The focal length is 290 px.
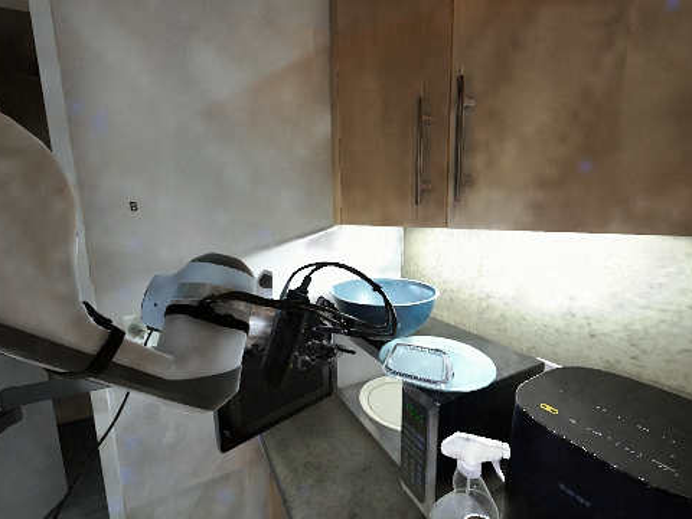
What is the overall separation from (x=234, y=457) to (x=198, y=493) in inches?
5.53

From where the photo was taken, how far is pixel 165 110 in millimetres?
697

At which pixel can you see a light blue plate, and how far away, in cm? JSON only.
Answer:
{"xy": [466, 358], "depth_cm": 70.2}

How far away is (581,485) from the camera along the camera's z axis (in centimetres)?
45.0

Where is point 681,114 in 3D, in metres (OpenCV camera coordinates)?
(0.333, -0.147, 0.337)

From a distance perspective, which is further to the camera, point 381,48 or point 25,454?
point 25,454

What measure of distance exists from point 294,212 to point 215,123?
0.33m

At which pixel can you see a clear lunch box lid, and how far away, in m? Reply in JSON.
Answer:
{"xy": [407, 356], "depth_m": 0.681}

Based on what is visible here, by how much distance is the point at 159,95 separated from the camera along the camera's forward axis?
68.7 cm

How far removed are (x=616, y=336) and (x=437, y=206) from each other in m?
0.43

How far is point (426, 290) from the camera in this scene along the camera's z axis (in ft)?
2.91

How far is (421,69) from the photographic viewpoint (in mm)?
610

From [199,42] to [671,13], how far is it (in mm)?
860

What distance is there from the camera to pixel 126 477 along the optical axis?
75.9cm

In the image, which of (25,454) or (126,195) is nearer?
(126,195)

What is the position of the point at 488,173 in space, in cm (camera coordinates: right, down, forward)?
(22.7, -14.2, 51.4)

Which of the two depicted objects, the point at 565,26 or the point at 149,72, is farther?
the point at 149,72

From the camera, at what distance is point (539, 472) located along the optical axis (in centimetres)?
49.7

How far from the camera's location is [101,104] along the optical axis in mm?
629

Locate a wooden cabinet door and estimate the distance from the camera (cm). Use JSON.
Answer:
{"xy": [388, 111], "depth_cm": 70.4}
